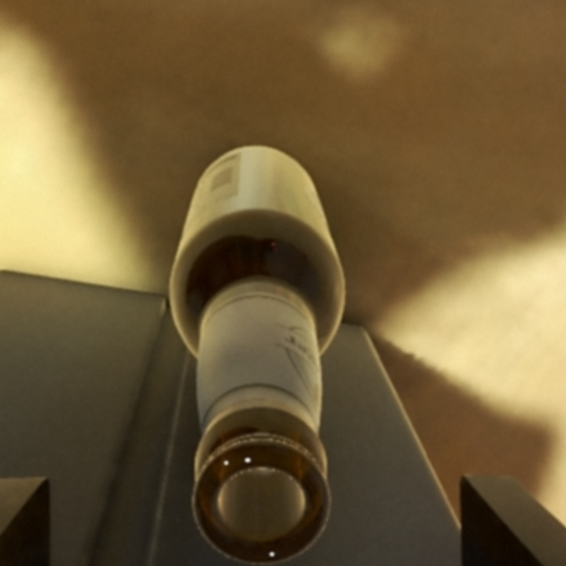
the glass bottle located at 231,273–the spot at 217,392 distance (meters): 0.058
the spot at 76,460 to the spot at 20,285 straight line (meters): 0.146
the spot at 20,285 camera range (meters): 0.358
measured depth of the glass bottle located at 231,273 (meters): 0.226
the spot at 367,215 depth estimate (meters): 0.373
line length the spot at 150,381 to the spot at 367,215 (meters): 0.135
